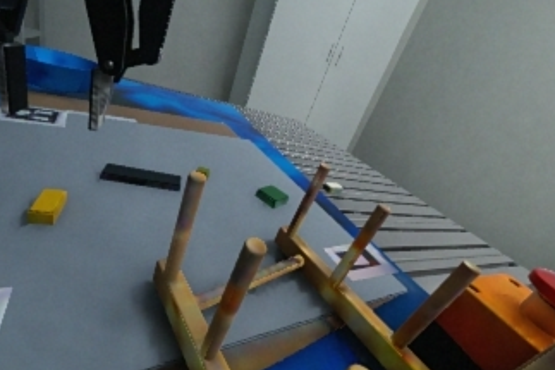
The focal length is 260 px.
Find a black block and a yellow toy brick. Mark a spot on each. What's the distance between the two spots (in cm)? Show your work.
Black block: at (109, 172), depth ≈ 26.4 cm
Yellow toy brick: at (47, 203), depth ≈ 19.6 cm
Offset in the image plane ≈ 2.6 cm
Depth offset = 26.4 − 19.6 = 6.8 cm
Straight-line distance = √(offset in the image plane² + depth offset²) = √(2.6² + 6.8²) = 7.3 cm
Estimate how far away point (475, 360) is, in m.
0.16
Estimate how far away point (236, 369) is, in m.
0.15
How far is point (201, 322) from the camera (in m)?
0.14
